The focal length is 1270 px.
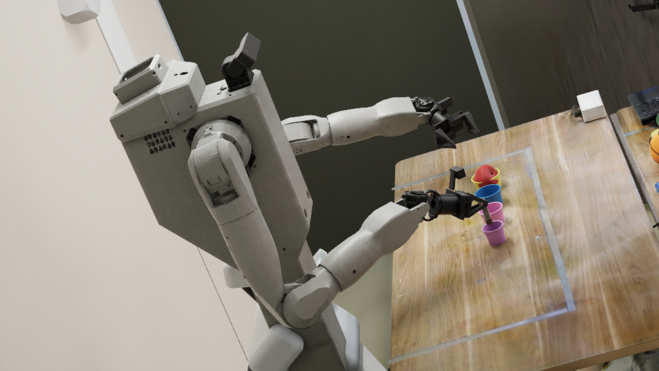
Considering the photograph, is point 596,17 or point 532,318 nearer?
point 532,318

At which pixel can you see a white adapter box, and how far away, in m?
(589,105), 4.097 m

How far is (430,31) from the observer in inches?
211.14

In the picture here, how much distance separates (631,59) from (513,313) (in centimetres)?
206.5

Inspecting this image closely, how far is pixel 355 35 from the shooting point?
5.383 metres

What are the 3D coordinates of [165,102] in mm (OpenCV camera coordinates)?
(-421, -213, 3259)

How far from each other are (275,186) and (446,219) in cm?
67.8

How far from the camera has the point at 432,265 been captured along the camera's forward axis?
3602 millimetres

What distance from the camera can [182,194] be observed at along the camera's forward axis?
3.405m

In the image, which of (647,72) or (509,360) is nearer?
(509,360)

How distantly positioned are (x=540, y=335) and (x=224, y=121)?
973 millimetres

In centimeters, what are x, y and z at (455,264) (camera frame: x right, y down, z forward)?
(35.2, 22.0, 355.8)

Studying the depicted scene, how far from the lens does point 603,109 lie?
4076 mm

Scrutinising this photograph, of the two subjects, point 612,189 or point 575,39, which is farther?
point 575,39

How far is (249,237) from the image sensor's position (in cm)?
320.7

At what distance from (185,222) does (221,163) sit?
0.333 meters

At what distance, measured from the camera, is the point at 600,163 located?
149.69 inches

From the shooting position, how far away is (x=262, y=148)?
334.1 centimetres

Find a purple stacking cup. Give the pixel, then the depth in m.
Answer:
[493,230], 3.544 m
